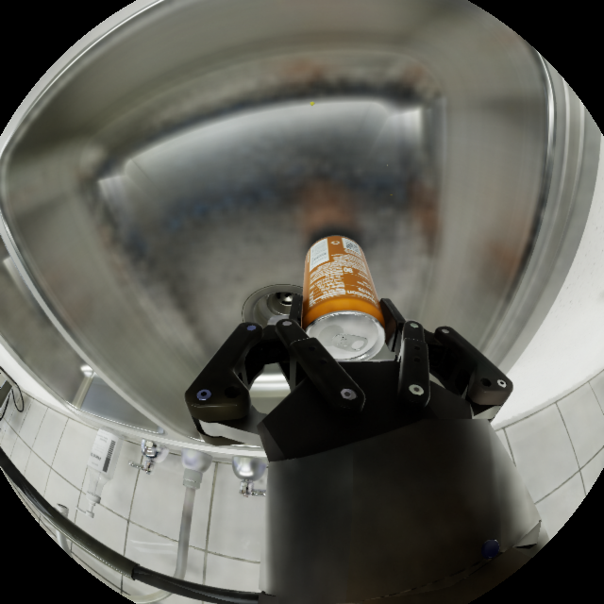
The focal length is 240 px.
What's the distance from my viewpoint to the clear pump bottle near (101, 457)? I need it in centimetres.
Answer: roughly 28.9 centimetres
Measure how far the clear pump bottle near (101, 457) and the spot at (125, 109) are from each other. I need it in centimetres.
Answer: roughly 57.9 centimetres
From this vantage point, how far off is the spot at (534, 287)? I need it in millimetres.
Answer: roughly 100 millimetres
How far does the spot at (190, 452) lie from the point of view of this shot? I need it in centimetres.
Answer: roughly 31.0 centimetres
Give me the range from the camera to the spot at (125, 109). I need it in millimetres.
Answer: roughly 107 millimetres
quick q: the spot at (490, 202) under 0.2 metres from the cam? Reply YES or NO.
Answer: YES
